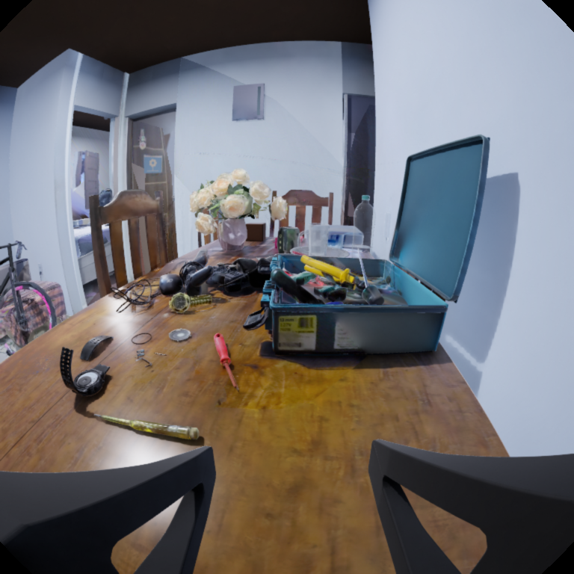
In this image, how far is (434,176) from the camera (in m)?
0.464

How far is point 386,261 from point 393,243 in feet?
0.175

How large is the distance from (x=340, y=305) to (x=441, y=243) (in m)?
0.248

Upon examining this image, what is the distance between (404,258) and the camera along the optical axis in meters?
0.598

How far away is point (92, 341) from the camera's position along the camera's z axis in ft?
1.237

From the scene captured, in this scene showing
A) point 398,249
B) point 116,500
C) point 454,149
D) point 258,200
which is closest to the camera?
point 116,500

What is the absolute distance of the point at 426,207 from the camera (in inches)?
19.73

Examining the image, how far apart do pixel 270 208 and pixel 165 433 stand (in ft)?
3.203

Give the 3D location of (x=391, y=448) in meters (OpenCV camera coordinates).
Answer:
(0.029, 0.045, 0.061)

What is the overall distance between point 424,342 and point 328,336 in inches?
6.65

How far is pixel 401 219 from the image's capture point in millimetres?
632

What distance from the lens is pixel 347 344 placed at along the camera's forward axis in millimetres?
399

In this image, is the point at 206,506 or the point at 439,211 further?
the point at 439,211

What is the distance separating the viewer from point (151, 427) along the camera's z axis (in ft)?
0.779

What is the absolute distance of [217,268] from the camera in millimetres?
697

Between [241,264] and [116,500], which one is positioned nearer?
[116,500]

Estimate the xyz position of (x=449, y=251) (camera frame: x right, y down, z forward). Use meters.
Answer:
(0.290, -0.063, 0.408)
